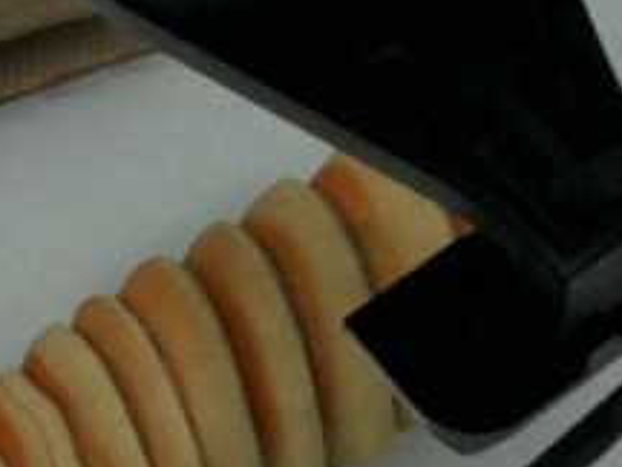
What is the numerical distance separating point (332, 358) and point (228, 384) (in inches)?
0.90

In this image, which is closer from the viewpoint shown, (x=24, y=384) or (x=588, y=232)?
(x=588, y=232)

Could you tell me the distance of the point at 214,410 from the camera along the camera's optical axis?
0.384m

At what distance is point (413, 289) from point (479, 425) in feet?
0.066

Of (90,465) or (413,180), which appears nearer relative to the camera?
(413,180)

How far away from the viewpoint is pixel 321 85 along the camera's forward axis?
24.0 centimetres

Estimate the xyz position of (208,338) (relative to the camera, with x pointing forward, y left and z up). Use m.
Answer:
(0.391, 0.020, -0.021)

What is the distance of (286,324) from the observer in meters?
0.393

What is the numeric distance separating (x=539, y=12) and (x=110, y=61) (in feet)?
0.828

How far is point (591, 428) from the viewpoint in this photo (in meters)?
0.221

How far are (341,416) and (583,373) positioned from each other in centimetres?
16.1

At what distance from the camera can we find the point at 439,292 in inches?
9.61

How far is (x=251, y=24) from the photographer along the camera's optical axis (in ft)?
0.782

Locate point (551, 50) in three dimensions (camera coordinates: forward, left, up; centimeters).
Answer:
(23.5, -2.9, 2.2)

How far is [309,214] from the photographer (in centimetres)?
40.8

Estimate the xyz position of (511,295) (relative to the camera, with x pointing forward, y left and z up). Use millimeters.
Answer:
(243, -25, -8)

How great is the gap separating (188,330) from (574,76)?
0.169 metres

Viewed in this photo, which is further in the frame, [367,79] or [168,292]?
[168,292]

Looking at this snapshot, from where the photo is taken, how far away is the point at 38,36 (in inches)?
19.14

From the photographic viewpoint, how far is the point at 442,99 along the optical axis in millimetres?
237

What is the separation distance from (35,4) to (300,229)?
4.16 inches
